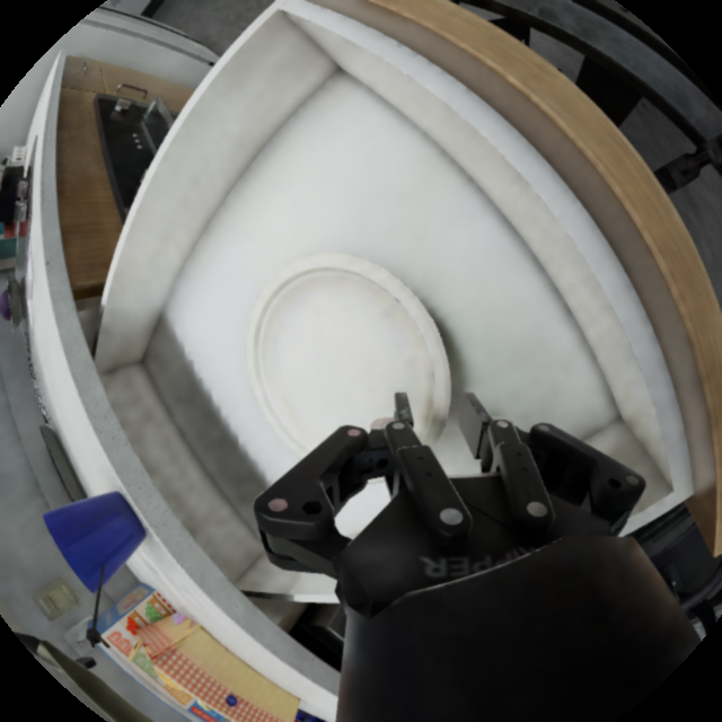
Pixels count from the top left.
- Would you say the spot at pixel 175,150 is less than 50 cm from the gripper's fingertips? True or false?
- true
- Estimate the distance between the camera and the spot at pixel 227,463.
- 36.7 cm
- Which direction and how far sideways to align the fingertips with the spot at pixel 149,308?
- left 32.2 cm
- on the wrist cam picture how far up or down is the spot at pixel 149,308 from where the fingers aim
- up 4.5 cm
